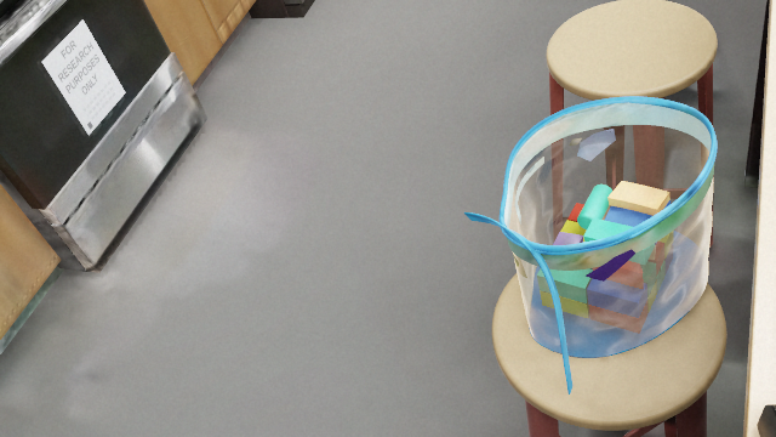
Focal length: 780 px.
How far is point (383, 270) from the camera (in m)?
2.273
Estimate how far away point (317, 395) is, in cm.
202.9
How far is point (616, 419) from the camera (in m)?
1.062
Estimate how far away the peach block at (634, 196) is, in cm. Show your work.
Actual size ≈ 7.7 cm
Opposite edges: (612, 192), (666, 204)
Size in pixels = √((666 − 612)² + (204 − 192)²) = 55 px
Distance = focal length × actual size ÷ size in pixels = 780 × 7.7 ÷ 55 = 109.2 cm
